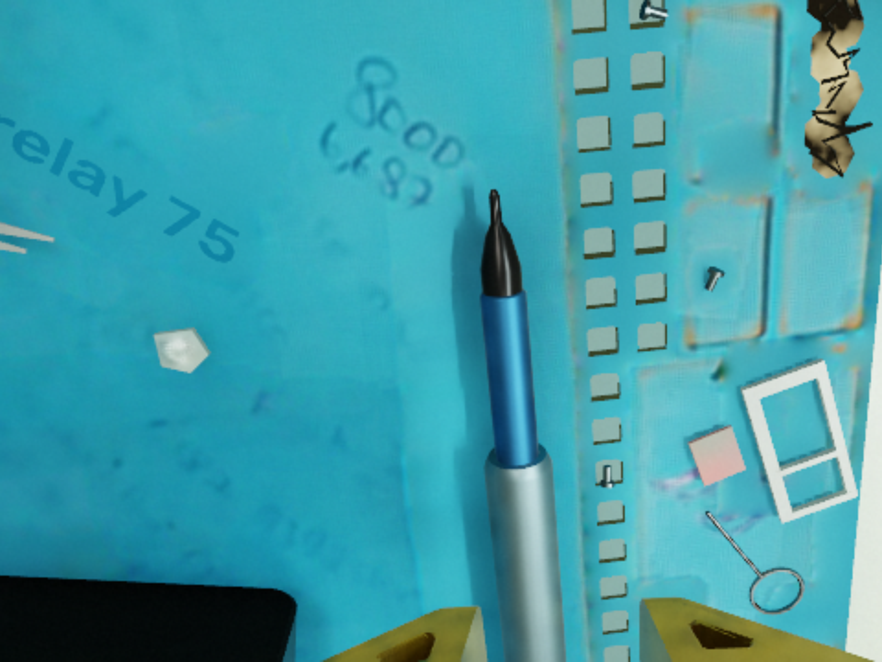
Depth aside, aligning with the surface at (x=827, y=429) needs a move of 5.1 centimeters right and 0.1 centimeters up.
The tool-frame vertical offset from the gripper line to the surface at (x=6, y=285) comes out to 3.2 centimeters up.
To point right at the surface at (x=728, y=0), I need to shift 2.5 centimeters right and 7.2 centimeters up.
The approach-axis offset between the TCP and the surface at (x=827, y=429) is 4.8 centimeters.
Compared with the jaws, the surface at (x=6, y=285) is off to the left.
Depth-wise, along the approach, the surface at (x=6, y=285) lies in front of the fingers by 3.8 centimeters.
